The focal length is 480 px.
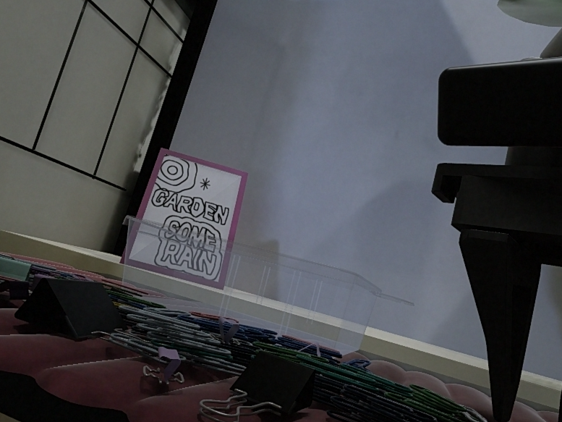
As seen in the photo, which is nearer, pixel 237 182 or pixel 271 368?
pixel 271 368

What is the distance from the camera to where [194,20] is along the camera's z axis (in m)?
0.927

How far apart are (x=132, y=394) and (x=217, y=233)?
20.77 inches

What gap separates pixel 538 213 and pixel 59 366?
175mm

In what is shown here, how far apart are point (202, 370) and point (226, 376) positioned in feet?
0.044

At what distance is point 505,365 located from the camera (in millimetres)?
192

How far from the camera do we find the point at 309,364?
176mm

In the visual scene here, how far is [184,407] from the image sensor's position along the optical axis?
4.88 inches

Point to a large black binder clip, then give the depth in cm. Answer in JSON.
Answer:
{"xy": [66, 302], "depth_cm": 16.9}

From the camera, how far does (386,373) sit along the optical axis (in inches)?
11.42

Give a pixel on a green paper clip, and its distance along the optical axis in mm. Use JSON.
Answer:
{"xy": [318, 370], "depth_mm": 164}

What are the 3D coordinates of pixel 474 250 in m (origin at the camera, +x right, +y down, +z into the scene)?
(0.079, 0.016, 0.195)

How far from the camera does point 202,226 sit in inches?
25.75

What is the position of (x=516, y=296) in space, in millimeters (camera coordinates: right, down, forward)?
(112, 40, 225)

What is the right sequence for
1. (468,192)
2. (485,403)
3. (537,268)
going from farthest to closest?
(485,403) → (537,268) → (468,192)

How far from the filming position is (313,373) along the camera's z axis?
15.0 cm

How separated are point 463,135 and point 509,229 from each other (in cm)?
7.0

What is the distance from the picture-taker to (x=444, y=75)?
0.138 meters

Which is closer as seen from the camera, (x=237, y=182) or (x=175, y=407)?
(x=175, y=407)
